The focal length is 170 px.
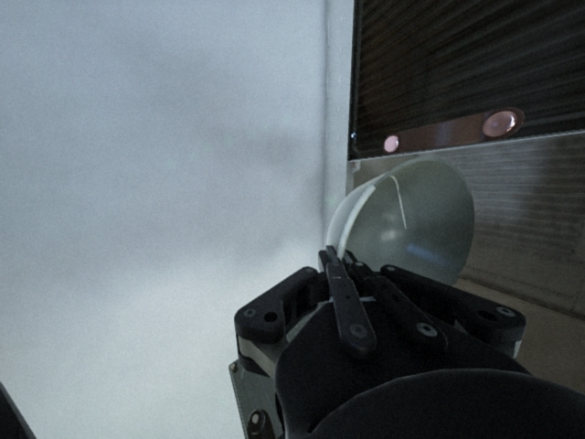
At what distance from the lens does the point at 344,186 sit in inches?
9.94

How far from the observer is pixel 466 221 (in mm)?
192

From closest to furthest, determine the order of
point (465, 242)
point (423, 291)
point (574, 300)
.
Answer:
1. point (423, 291)
2. point (465, 242)
3. point (574, 300)

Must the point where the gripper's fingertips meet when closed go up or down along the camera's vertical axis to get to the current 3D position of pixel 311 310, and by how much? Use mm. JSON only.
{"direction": "down", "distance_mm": 24}

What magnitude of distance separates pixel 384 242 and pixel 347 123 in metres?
0.173

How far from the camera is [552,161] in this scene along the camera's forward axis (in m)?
0.257

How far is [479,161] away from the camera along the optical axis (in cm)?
31.9

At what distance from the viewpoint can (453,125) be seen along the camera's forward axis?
0.135 metres

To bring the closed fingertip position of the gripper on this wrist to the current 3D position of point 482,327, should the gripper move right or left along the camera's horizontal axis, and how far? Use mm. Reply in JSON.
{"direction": "right", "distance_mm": 38}

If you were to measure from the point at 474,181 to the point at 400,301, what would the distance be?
405 millimetres

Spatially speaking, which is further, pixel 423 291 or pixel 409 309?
pixel 423 291

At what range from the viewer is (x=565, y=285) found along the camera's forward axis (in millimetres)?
262

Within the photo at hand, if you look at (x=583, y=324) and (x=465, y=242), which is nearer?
(x=465, y=242)

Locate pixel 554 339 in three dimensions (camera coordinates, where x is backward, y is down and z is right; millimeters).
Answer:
(-221, 153, 333)

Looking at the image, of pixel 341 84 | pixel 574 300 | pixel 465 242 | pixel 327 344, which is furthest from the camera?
pixel 574 300

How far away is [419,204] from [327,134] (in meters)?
0.160

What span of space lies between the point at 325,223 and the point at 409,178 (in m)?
0.139

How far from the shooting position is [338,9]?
8.67 inches

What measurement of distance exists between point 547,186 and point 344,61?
1.166 feet

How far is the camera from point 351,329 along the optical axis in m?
0.062

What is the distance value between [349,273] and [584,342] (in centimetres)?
35.6

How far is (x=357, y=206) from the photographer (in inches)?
5.21

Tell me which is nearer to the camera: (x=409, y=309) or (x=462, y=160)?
(x=409, y=309)

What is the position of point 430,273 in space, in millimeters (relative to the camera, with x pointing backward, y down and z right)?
(-217, 67, 172)

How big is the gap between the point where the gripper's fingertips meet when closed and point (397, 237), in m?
0.133

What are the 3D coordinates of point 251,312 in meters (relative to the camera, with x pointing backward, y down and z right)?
(-0.078, 0.042, -0.018)

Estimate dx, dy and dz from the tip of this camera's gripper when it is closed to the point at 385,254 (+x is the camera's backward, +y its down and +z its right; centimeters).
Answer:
(-8.0, 1.5, 9.2)
